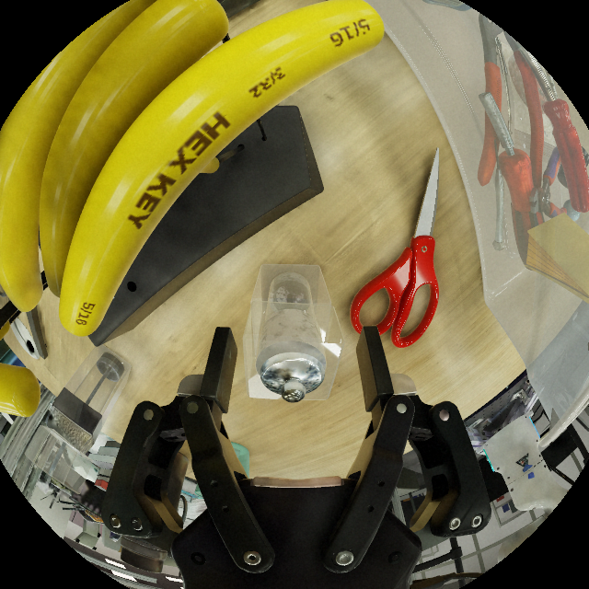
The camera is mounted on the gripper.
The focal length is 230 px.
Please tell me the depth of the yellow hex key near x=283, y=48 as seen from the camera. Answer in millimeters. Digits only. 15
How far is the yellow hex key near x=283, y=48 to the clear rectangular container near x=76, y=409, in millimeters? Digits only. 250
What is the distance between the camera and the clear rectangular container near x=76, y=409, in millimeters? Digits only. 120
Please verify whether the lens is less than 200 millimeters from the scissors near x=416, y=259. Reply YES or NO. YES
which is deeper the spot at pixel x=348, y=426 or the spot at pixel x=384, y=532 spot at pixel x=348, y=426
